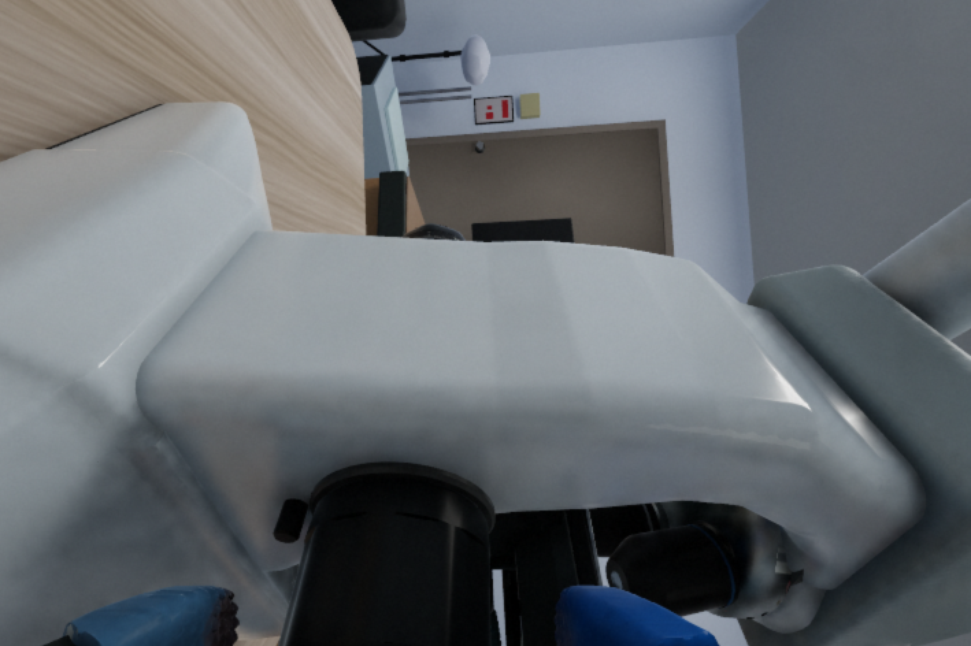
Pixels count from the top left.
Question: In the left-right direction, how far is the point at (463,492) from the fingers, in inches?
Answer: right: 0.6

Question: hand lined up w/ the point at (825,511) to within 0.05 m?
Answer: No.

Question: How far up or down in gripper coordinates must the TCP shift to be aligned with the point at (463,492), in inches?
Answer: up: 0.8

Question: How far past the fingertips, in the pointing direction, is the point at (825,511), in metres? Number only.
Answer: 0.015

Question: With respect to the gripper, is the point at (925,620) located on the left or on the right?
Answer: right

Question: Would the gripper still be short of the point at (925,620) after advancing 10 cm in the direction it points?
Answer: No.

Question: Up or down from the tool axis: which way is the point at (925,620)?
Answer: down

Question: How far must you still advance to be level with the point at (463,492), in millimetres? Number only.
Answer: 12

